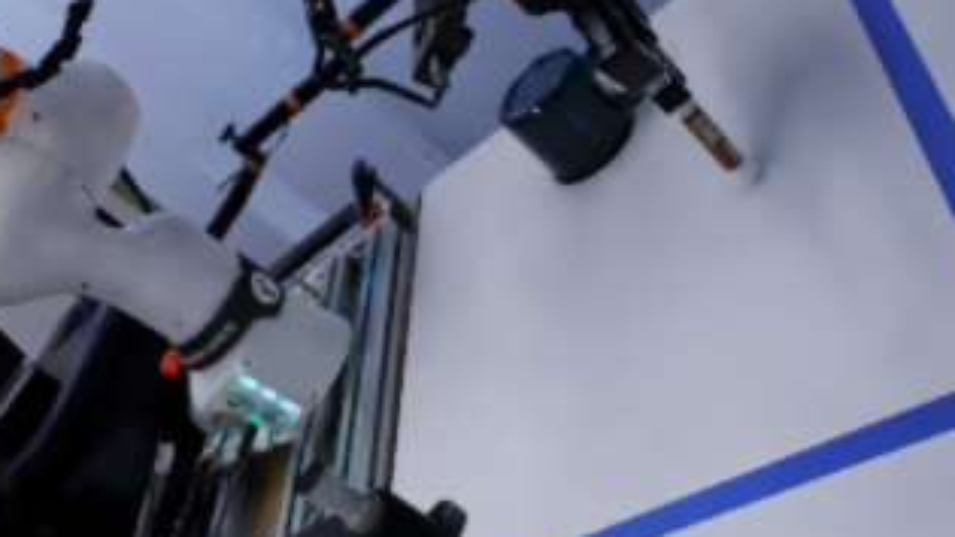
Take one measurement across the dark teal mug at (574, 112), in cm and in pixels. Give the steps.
Physical size ≈ 12.8 cm
Endpoints: (527, 65), (616, 154)
Size in the image = sqrt((616 - 527)^2 + (154 - 65)^2) = 126 px
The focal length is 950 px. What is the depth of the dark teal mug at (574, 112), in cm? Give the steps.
Depth = focal length * physical size / size in the image = 950 * 12.8 / 126 = 96.5 cm
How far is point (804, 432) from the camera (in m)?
0.591
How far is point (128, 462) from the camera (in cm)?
107.4
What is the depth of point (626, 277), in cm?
80.6
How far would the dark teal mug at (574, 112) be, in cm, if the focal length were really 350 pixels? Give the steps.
Depth = focal length * physical size / size in the image = 350 * 12.8 / 126 = 35.6 cm
